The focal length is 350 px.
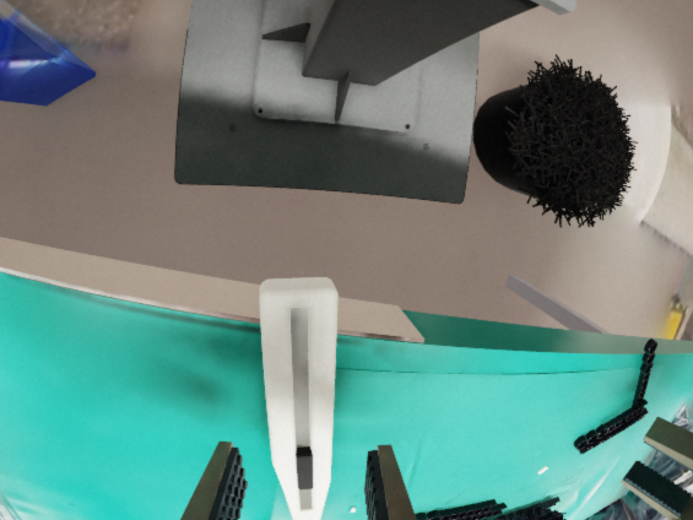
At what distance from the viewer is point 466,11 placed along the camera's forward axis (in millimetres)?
199

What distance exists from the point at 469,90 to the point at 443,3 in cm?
40.6

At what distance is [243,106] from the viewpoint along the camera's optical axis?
48.7cm

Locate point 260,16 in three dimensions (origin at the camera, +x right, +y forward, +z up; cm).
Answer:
(-12.8, 44.7, 38.0)

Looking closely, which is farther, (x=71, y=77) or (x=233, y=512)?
(x=71, y=77)

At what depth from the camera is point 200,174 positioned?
1.654 ft

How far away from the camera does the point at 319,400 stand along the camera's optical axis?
106 millimetres

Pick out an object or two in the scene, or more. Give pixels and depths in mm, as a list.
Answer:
- white utility knife (301, 385): 107 mm
- black plastic strip (483, 515): 173 mm

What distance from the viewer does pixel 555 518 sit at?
184mm

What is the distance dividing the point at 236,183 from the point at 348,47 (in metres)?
0.28

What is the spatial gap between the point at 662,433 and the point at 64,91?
1121 mm

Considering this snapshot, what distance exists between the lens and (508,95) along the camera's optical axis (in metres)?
0.73

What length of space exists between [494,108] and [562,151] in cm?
22.3

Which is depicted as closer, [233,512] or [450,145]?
[233,512]

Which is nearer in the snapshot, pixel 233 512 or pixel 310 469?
pixel 233 512

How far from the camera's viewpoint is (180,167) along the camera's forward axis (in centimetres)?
49.3

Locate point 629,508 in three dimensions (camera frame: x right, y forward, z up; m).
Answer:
(0.349, 0.251, -0.295)

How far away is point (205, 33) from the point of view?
0.44 metres
